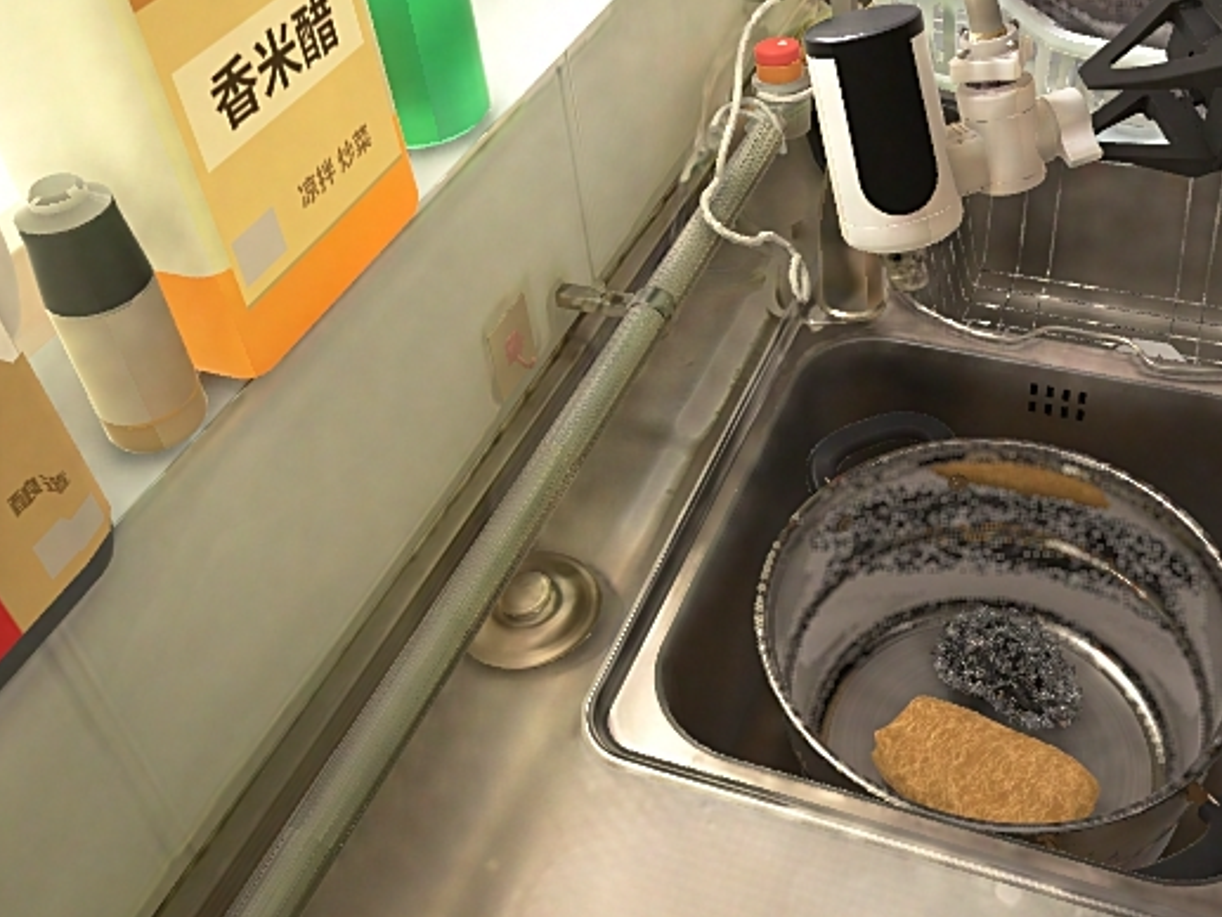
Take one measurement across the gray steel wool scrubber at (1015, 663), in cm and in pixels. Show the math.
Physical size: about 10.3 cm
Edge pixels: (945, 624), (1079, 699)
Apparent size = sqrt((1079 - 945)^2 + (699 - 624)^2) = 154 px
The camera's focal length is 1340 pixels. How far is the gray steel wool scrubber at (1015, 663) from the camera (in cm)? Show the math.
Depth = focal length * physical size / apparent size = 1340 * 10.3 / 154 = 89.6 cm
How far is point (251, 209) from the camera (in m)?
0.562
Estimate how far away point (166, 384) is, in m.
0.549
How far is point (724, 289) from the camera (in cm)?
100.5
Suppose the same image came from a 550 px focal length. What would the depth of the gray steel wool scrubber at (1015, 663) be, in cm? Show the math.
Depth = focal length * physical size / apparent size = 550 * 10.3 / 154 = 36.8 cm
